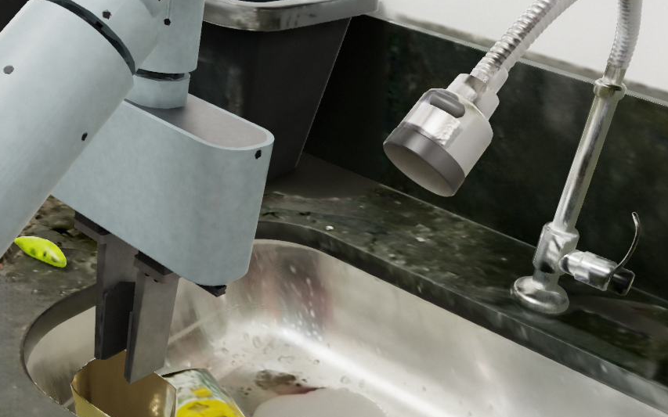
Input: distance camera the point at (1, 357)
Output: 526mm
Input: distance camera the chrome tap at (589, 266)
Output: 670mm
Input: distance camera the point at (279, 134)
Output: 808mm
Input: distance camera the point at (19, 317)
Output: 568mm
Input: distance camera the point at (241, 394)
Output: 713mm
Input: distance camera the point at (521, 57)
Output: 774mm
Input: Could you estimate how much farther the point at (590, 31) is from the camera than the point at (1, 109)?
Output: 445mm
